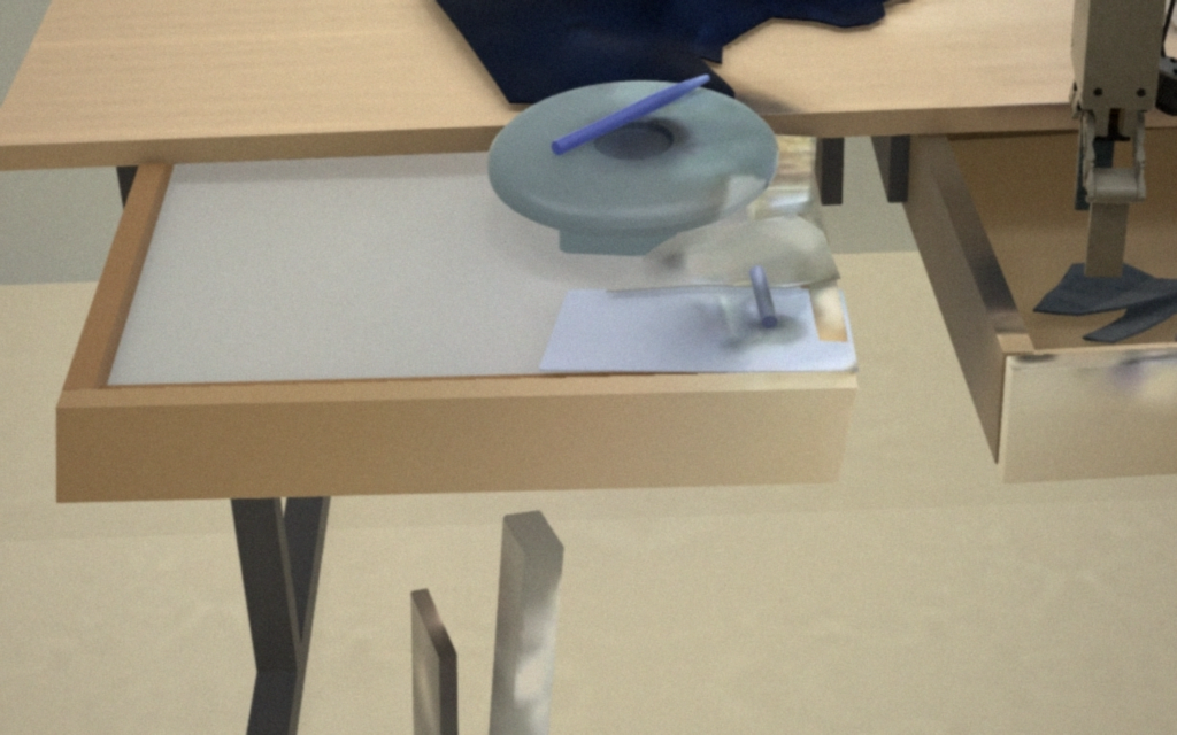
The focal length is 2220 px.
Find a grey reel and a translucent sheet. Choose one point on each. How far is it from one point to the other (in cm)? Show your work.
Grey reel: pixel (681, 157), depth ≈ 128.4 cm
Translucent sheet: pixel (729, 260), depth ≈ 124.3 cm
Offset in the image plane ≈ 6.6 cm
Depth offset = 128.4 - 124.3 = 4.1 cm
Total distance = √(offset in the image plane² + depth offset²) = √(6.6² + 4.1²) = 7.8 cm
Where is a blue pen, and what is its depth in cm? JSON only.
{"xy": [615, 122], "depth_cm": 131.0}
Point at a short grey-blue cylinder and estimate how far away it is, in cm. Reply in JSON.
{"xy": [766, 307], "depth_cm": 119.0}
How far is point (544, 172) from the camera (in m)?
1.277
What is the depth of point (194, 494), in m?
1.169
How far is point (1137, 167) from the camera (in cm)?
122.2
